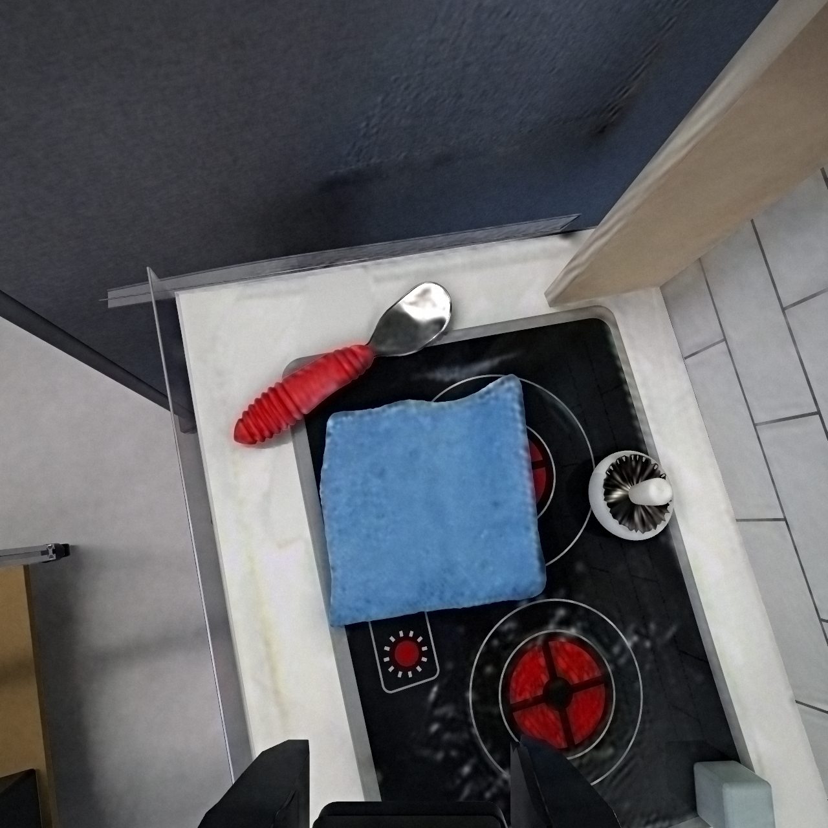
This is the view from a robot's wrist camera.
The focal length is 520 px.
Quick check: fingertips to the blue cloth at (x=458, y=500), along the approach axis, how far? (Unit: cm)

Approximately 12.2 cm.

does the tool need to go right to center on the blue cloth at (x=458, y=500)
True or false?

True.

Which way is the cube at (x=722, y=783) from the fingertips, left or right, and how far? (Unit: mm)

Right: 146 mm.

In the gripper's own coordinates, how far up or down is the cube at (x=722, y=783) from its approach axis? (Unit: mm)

Down: 71 mm.

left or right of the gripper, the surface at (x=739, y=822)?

Right.

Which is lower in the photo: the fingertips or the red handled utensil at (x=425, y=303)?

The fingertips.

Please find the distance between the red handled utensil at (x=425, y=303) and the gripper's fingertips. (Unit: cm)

Approximately 21.8 cm.

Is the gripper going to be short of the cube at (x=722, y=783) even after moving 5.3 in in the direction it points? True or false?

False.

